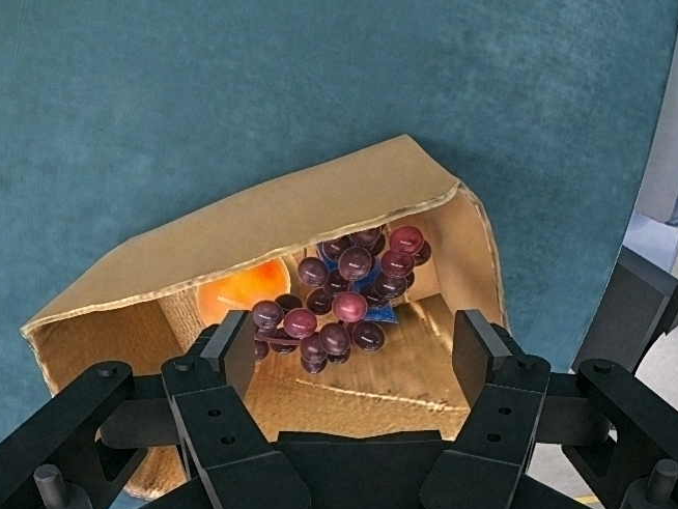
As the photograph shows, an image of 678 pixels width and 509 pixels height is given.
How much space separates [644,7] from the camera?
12.05 inches

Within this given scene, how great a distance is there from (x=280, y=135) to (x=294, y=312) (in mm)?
131

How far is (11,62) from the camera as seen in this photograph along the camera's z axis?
0.30 meters

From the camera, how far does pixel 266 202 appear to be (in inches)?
11.02

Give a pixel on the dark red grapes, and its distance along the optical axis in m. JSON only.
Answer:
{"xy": [301, 320], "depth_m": 0.281}

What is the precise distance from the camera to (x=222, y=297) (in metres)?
0.31

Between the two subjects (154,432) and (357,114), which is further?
(357,114)

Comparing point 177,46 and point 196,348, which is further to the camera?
point 177,46

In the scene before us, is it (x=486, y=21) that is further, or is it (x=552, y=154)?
(x=552, y=154)

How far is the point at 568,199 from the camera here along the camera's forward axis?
363 mm

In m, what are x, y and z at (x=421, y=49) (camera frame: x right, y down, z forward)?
(0.059, -0.145, 0.316)

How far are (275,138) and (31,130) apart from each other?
0.20 meters

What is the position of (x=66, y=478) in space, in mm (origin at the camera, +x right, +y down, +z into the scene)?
(-51, 44, 75)

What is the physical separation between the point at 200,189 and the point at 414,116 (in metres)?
0.17

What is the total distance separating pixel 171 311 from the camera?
0.38 metres

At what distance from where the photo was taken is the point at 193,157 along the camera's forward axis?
33.6 centimetres

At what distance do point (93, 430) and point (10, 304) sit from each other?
1.256 ft

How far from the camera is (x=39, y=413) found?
83 millimetres
